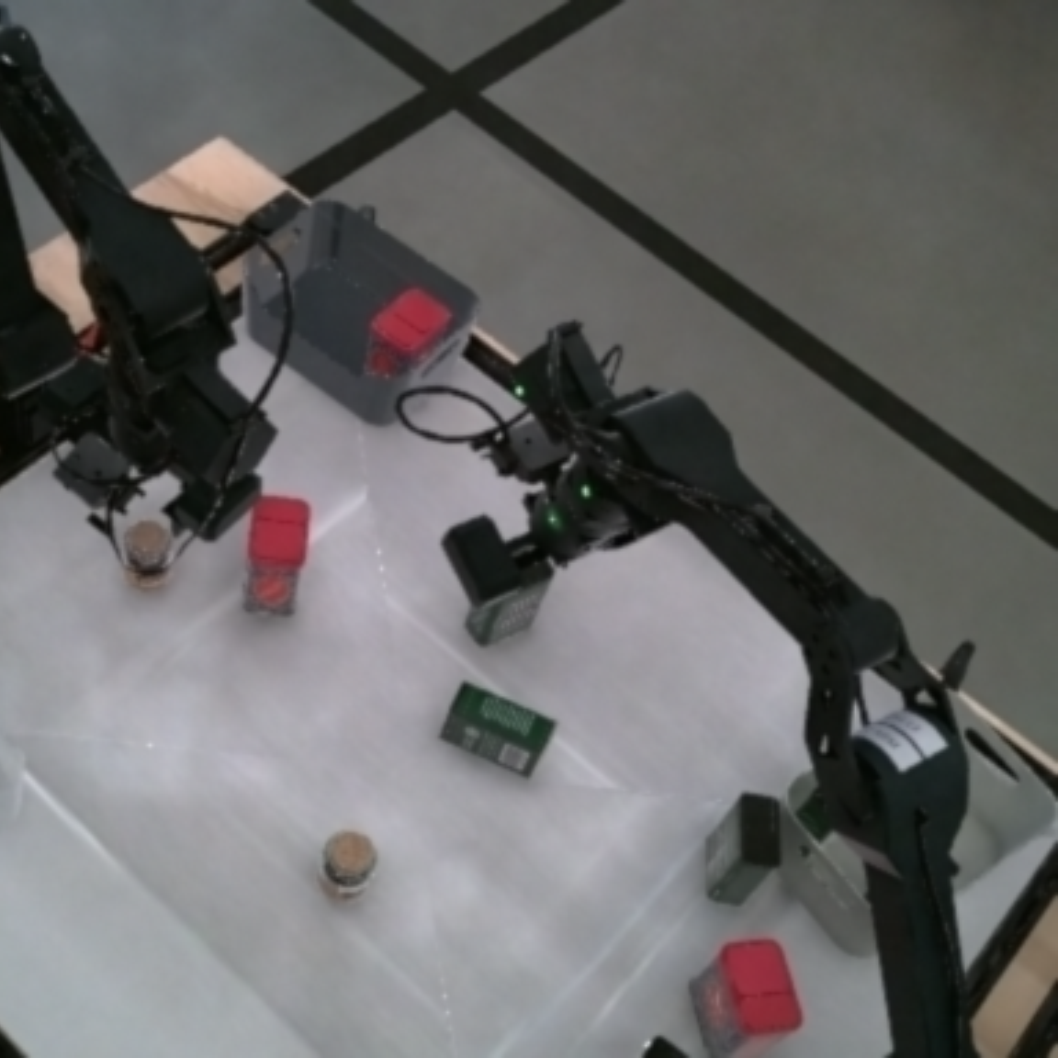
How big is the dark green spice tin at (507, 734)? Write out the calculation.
Actual size ≈ 8.1 cm
Edges: (449, 707), (545, 752)
Apparent size = sqrt((545 - 449)^2 + (752 - 707)^2) = 106 px
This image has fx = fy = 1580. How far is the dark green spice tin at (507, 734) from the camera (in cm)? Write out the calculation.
Distance = focal length * actual size / apparent size = 1580 * 8.1 / 106 = 120.7 cm
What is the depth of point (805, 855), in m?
1.236
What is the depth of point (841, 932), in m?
1.195
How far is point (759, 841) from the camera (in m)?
1.166
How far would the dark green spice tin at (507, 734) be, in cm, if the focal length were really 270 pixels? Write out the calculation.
Distance = focal length * actual size / apparent size = 270 * 8.1 / 106 = 20.6 cm
